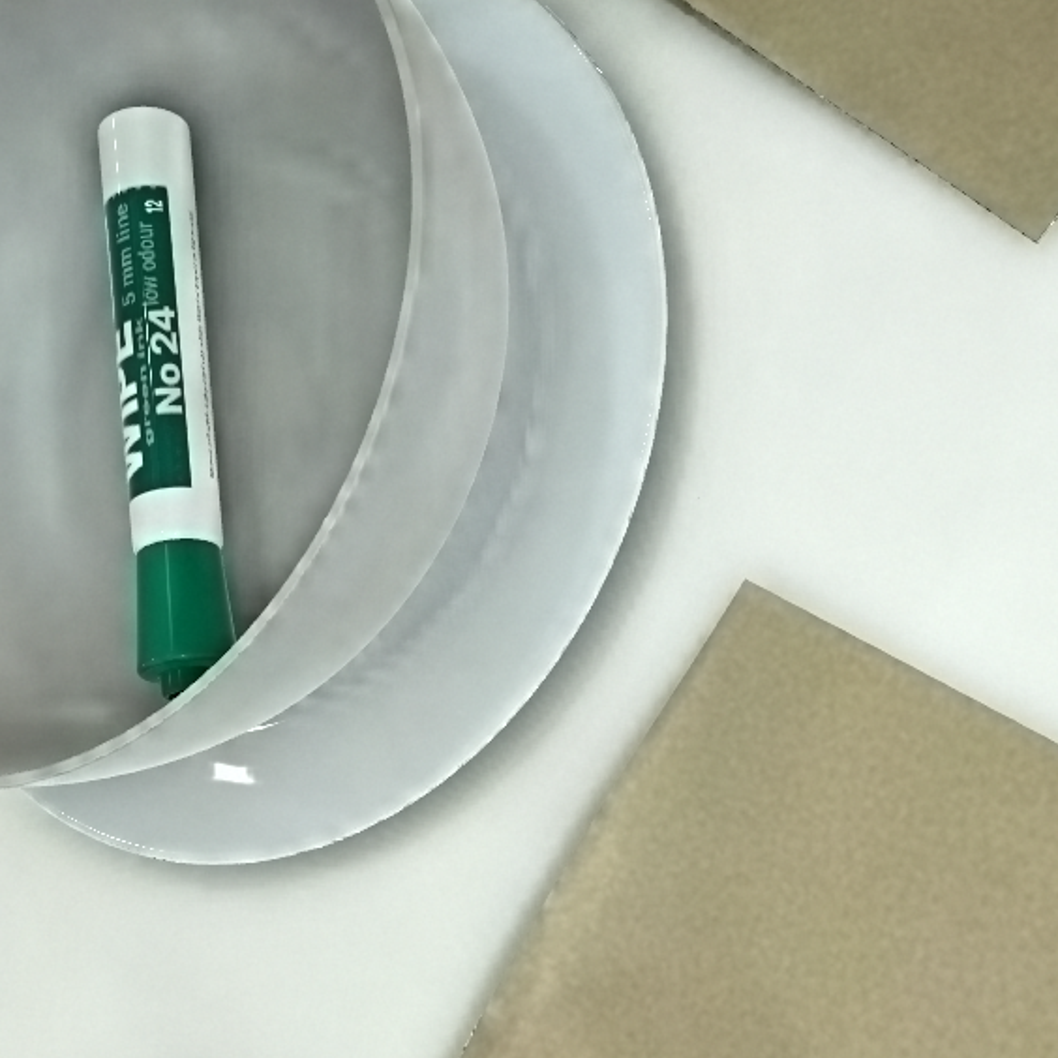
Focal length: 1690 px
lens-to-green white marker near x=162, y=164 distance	33.6 centimeters
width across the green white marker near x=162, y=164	1.8 centimeters
